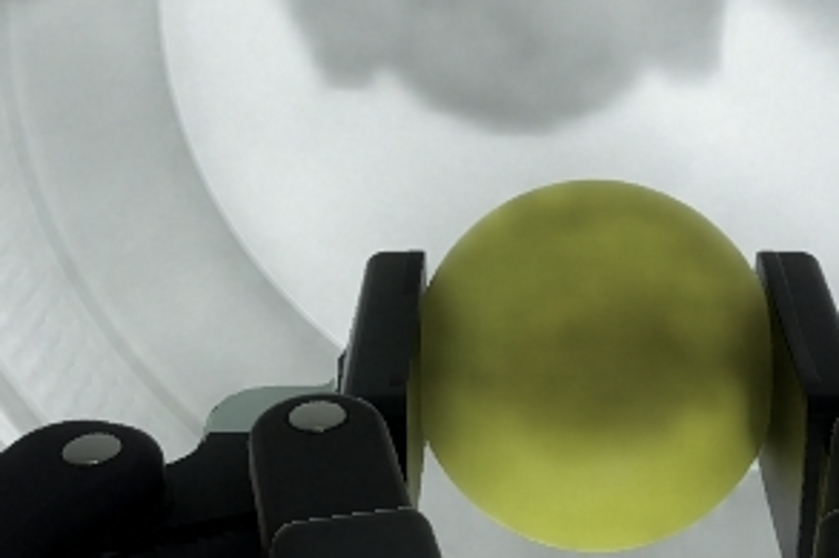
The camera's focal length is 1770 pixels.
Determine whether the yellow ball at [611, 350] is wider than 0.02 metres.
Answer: Yes
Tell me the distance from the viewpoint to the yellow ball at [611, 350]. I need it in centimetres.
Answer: Looks like 17.4 centimetres.
